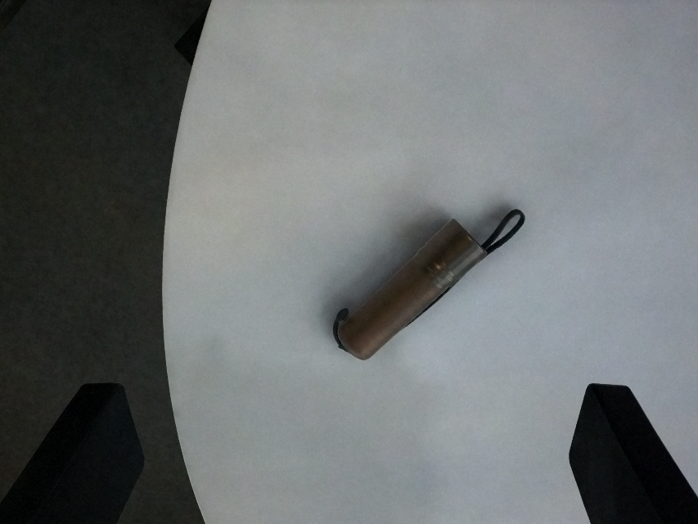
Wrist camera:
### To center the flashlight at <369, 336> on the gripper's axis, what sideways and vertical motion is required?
right by 0.001 metres, then down by 0.093 metres

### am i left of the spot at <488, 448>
yep

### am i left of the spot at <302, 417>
nope

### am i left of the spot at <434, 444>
yep

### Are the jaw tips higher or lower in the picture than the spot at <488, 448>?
higher

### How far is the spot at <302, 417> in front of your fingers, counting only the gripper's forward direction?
0.145 metres

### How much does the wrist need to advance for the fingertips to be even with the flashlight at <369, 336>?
0.135 metres

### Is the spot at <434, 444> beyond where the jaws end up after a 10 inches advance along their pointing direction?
nope

